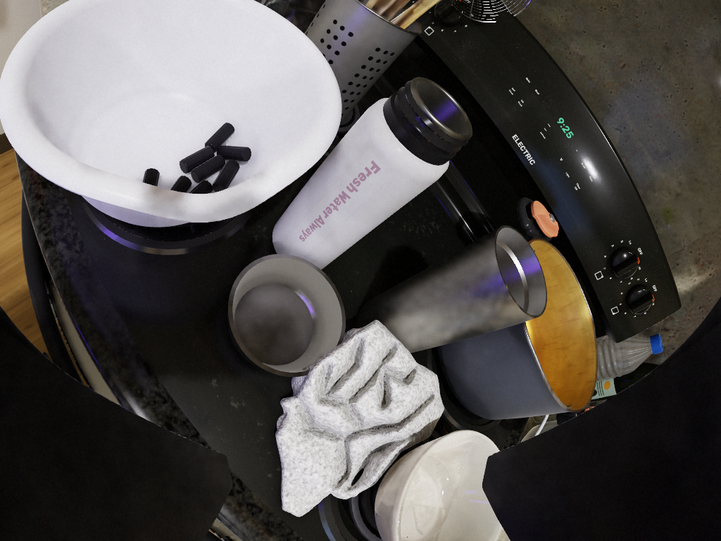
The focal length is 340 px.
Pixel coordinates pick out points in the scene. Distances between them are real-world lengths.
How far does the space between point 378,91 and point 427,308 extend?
1.495ft

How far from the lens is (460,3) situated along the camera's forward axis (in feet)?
1.231

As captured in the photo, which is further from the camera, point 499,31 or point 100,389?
point 499,31

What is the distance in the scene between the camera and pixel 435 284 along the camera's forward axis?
0.271m

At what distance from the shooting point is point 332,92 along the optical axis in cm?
26.2

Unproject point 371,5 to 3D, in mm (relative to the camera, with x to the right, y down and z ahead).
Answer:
(12, -282, 280)

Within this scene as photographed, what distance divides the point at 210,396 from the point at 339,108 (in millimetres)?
270

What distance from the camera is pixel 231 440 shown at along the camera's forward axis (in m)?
0.252

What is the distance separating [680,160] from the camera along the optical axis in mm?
370

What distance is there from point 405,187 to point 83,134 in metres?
0.315

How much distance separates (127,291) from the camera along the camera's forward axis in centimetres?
24.6

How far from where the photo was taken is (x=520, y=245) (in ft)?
0.880

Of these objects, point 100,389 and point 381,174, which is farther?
point 100,389

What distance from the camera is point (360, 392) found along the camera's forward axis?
29.2 cm

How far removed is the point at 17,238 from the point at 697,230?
6.225 feet

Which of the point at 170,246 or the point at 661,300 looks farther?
the point at 661,300

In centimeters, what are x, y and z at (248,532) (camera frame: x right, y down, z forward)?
(-9.6, 22.5, 21.6)
